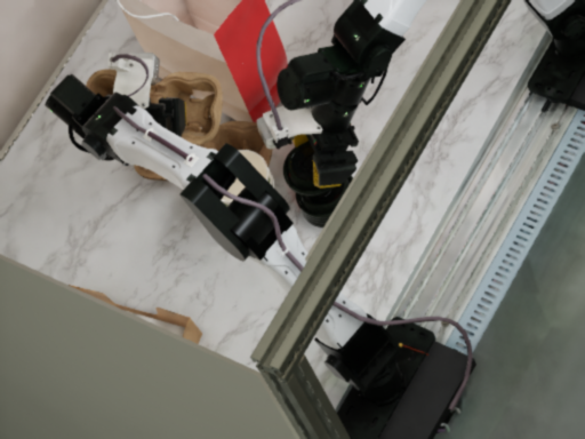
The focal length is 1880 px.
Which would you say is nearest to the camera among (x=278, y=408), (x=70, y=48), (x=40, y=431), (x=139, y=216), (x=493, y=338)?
(x=278, y=408)

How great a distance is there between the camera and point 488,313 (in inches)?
105.02

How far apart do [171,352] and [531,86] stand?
122.1 centimetres

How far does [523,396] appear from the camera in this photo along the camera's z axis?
102.11 inches

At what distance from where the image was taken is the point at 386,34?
2502 mm

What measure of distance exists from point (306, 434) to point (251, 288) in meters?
1.033

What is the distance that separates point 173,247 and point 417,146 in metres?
1.188

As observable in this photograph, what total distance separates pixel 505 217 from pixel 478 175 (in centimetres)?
8.0

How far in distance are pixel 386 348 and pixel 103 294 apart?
0.456 m

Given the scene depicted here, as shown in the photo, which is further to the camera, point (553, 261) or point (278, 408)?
point (553, 261)

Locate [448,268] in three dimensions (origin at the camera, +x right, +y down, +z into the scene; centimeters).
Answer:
(22.5, 7.0, 271.7)

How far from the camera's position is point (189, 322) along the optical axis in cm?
270.8

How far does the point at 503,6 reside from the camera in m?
1.742

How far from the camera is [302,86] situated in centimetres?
251.3

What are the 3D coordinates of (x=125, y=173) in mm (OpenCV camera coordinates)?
(-260, -72, 2927)

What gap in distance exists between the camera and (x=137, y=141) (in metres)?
2.442

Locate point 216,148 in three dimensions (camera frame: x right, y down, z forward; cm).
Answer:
(-11.5, -10.8, 286.1)

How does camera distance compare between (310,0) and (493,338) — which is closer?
(493,338)

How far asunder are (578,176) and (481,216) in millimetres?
152

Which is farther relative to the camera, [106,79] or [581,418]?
[106,79]

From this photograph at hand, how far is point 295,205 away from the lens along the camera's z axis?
9.274 ft

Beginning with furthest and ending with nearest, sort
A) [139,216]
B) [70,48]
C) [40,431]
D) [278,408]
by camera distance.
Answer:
1. [70,48]
2. [139,216]
3. [40,431]
4. [278,408]

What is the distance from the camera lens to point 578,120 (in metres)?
2.784
